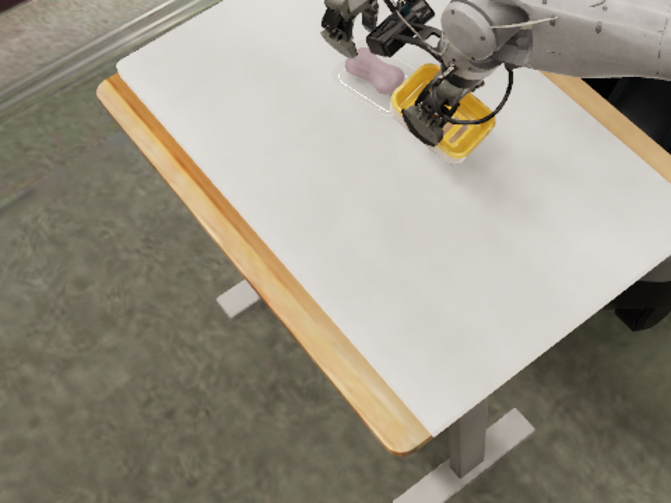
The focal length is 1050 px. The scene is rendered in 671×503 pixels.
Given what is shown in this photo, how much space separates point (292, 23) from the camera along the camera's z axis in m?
1.69

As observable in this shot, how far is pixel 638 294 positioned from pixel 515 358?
0.62m

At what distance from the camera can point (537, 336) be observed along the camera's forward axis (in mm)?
1367

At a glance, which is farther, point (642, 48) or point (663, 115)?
point (663, 115)

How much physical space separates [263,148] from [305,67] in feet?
0.54

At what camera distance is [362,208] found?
149.6 cm

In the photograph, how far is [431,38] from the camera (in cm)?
164.8

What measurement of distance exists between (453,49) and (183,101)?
577 mm

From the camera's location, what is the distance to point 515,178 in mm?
1497

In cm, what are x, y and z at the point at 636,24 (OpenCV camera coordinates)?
(30.9, -23.3, 106.3)

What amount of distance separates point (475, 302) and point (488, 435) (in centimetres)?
64.5

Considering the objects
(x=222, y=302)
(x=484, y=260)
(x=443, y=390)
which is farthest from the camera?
(x=222, y=302)

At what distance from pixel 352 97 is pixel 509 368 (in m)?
0.51

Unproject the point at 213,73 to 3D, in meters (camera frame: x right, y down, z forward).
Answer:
(-0.193, -0.281, 1.655)

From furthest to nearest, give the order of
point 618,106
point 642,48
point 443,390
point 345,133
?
point 618,106
point 345,133
point 443,390
point 642,48

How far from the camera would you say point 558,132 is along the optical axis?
1.53 metres

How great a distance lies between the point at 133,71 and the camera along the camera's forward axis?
1.67 meters

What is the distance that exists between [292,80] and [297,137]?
112 mm

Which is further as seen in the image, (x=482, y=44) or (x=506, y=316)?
(x=506, y=316)

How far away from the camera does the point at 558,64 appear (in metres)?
1.13

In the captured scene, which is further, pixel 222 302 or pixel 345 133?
pixel 222 302

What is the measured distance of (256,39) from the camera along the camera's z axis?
168.3 centimetres

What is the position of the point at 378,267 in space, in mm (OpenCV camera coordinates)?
(59, 22, 1444)
